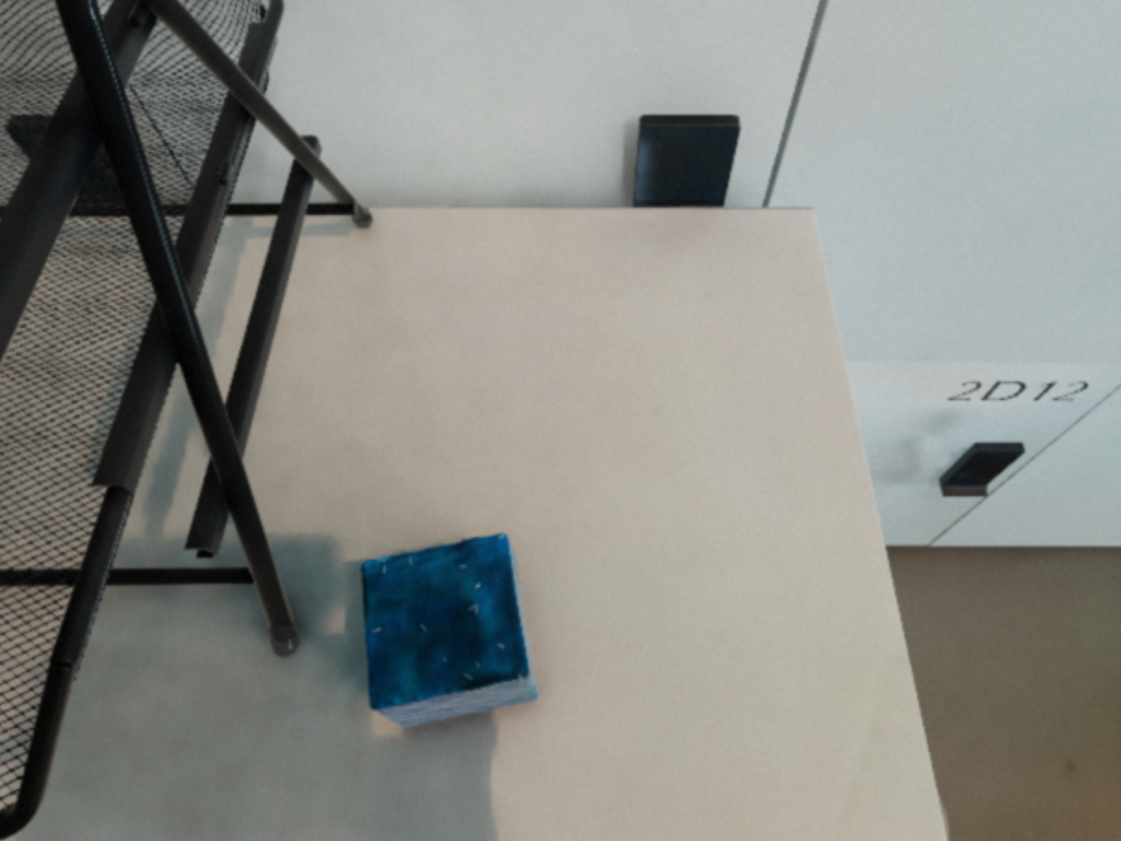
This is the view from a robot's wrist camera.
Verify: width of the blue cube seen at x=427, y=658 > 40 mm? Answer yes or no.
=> Yes.
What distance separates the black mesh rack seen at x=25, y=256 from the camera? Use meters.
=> Looks like 0.185 m.
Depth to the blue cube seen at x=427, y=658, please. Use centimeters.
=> It's 28.0 cm away.
